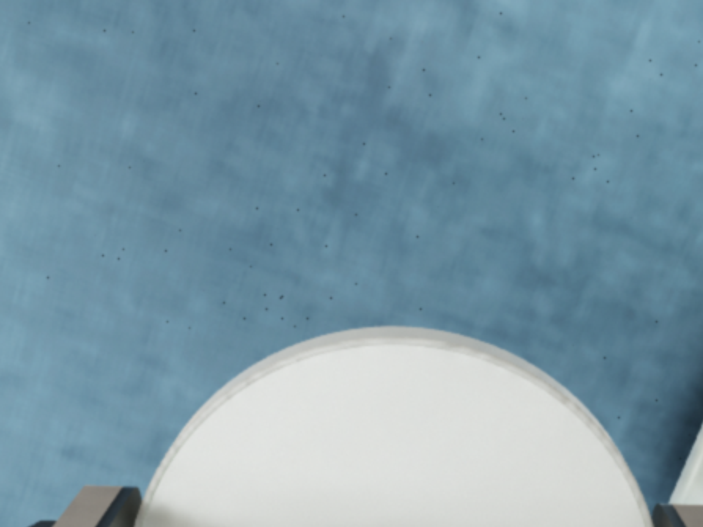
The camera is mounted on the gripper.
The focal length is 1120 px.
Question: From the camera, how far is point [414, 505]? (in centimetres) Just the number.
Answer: 14.4

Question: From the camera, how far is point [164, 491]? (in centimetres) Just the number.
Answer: 14.5

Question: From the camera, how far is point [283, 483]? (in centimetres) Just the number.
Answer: 14.4

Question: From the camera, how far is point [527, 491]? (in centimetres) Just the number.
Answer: 14.3

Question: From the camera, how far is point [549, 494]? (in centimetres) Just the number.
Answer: 14.3

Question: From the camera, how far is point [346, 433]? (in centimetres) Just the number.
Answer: 14.3

